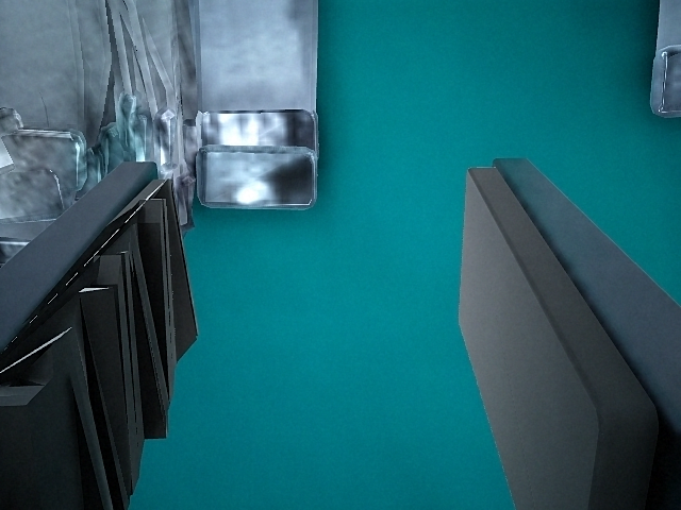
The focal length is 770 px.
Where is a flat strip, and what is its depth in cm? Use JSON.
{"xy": [210, 130], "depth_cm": 15.1}
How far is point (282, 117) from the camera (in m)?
0.151
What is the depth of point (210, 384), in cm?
18.2
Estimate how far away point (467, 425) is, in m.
0.186
